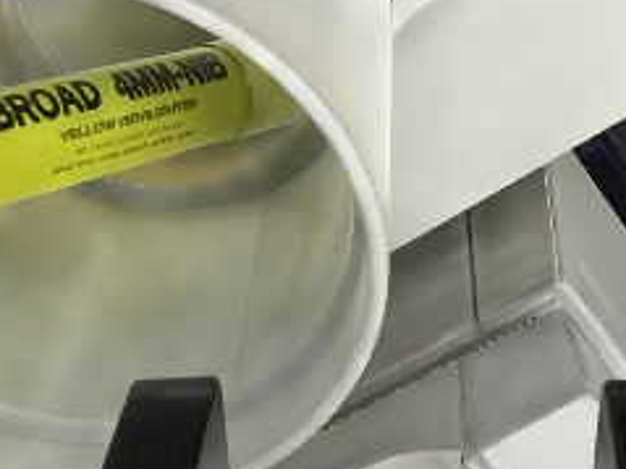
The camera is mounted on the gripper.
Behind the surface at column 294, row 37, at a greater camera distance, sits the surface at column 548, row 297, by 13.1 centimetres.
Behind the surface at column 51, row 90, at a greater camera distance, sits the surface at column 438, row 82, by 8.4 centimetres.
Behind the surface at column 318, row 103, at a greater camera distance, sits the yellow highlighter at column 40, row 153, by 3.4 centimetres.
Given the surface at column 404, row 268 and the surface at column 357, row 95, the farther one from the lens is the surface at column 404, row 268.
